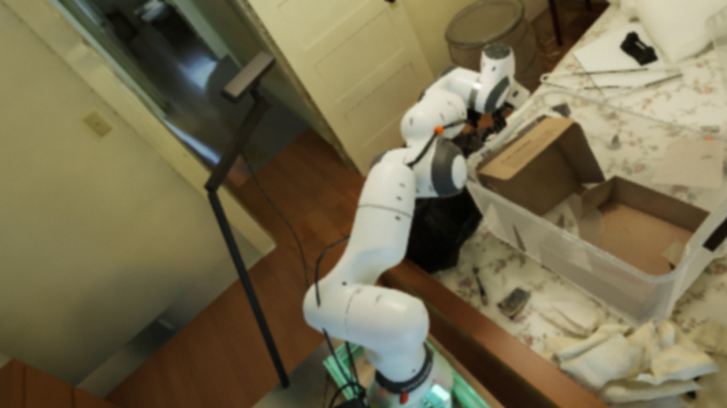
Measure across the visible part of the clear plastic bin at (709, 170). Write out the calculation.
Actual size ≈ 43.2 cm
Edges: (554, 272), (655, 116)
Size in the image = √((655 − 554)² + (272 − 116)²) = 186 px
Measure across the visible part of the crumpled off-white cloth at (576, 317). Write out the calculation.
Actual size ≈ 13.2 cm
Edges: (544, 302), (595, 327)
Size in the image = √((595 − 544)² + (327 − 302)²) = 57 px
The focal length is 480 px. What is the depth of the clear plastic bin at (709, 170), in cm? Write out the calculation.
Distance = focal length × actual size / size in the image = 480 × 43.2 / 186 = 111.5 cm
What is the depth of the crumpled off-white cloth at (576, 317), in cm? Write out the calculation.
Distance = focal length × actual size / size in the image = 480 × 13.2 / 57 = 111.2 cm
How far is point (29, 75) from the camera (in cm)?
200.1
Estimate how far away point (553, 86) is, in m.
1.67
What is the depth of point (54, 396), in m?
1.75
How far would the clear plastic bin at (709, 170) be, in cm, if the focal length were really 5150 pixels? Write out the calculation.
Distance = focal length × actual size / size in the image = 5150 × 43.2 / 186 = 1196.1 cm
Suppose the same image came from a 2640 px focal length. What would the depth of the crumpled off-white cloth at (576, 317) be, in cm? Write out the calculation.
Distance = focal length × actual size / size in the image = 2640 × 13.2 / 57 = 611.4 cm
